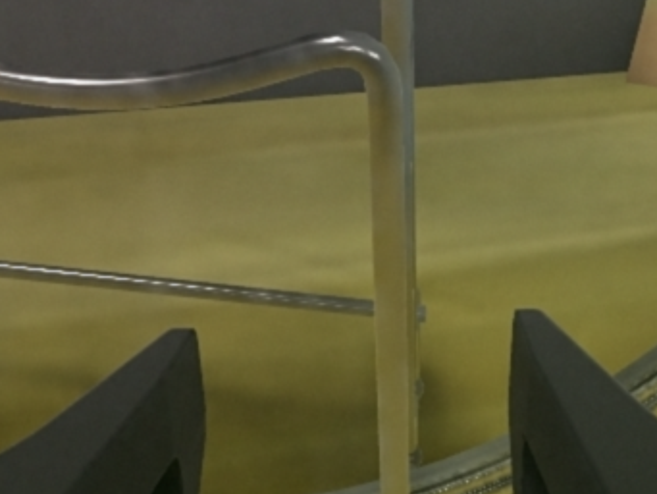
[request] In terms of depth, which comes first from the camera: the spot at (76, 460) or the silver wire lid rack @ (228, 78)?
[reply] The spot at (76, 460).
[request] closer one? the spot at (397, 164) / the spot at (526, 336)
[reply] The spot at (526, 336).
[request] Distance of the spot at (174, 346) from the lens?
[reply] Roughly 0.122 m.
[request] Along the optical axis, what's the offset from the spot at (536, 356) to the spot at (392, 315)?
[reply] Roughly 0.053 m.
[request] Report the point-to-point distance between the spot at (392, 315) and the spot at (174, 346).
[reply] Roughly 0.046 m.
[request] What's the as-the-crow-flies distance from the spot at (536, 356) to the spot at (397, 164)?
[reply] Roughly 0.046 m.
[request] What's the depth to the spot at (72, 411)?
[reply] Roughly 0.104 m.
